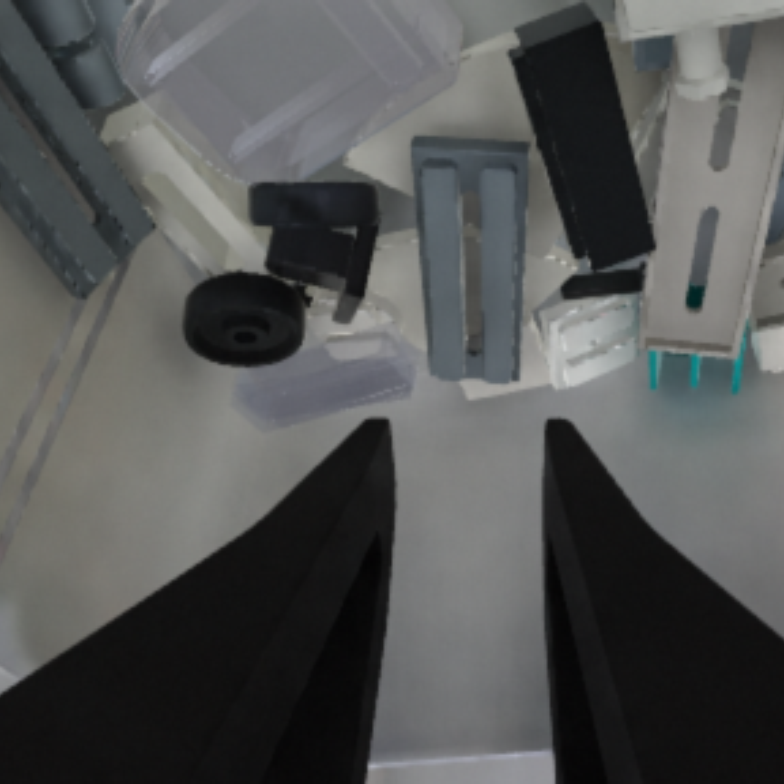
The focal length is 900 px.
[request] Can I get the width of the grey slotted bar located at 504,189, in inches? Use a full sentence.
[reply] The span of the grey slotted bar located at 504,189 from edge to edge is 0.6 inches.
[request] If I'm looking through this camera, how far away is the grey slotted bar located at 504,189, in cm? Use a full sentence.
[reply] From the viewpoint of this photo, the grey slotted bar located at 504,189 is 12.2 centimetres away.
